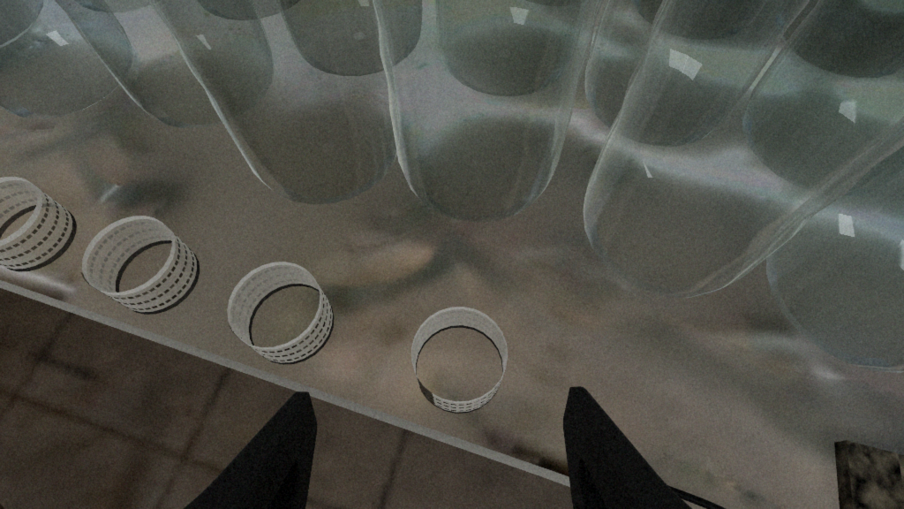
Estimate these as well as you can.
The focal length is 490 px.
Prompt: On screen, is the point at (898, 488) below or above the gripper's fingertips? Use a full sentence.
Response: In the frame, the point at (898, 488) is below the gripper's fingertips.

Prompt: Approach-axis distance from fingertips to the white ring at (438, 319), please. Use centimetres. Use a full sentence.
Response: The forward distance from the fingertips along the gripper's axis to the white ring at (438, 319) is 5.5 cm.

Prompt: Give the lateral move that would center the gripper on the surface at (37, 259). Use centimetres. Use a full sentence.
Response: The arm's lateral step to align the jaws with the surface at (37, 259) is 16.5 cm to the left.

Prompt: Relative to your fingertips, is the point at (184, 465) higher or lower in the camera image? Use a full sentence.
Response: In the camera image, the point at (184, 465) appears lower than the fingertips.

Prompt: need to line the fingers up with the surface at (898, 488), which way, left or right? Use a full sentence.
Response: Relative to my fingers, the surface at (898, 488) is on my right.

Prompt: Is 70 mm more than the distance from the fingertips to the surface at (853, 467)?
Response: no

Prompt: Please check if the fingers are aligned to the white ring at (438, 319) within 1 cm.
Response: no

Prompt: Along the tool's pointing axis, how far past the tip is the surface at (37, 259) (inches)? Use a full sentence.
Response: Depth-wise, along the approach, the surface at (37, 259) lies in front of the fingers by 3.4 in.

